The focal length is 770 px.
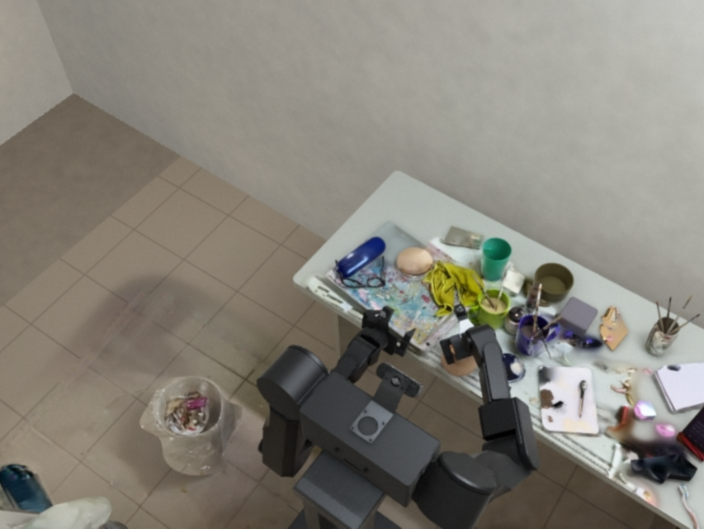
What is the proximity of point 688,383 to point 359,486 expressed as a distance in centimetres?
105.6

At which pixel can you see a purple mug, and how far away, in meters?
(526, 322), 2.174 meters

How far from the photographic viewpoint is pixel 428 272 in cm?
233.4

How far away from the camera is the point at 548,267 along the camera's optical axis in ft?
7.573

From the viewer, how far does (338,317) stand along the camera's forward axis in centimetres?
268.0

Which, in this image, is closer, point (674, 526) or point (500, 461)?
point (500, 461)

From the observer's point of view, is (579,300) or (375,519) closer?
(579,300)

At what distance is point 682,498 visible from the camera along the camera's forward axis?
1928 mm

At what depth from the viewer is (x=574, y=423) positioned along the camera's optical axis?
6.716 feet

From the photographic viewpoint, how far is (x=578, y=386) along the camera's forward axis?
2.115 m

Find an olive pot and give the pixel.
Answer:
(548,278)

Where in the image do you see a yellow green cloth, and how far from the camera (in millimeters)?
(469,288), 2269 millimeters

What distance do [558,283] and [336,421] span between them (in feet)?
3.528

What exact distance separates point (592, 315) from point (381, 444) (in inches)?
38.71

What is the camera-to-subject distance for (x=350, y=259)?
231.0 centimetres

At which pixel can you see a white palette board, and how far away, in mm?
[565, 381], 2124 mm

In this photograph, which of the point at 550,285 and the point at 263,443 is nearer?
the point at 263,443

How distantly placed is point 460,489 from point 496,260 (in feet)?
3.159

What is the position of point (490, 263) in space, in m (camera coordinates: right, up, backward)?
(0.405, 0.004, -2.261)

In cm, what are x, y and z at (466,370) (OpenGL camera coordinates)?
(31.6, -29.2, -213.0)

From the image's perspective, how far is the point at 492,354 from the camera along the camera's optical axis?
189.1cm
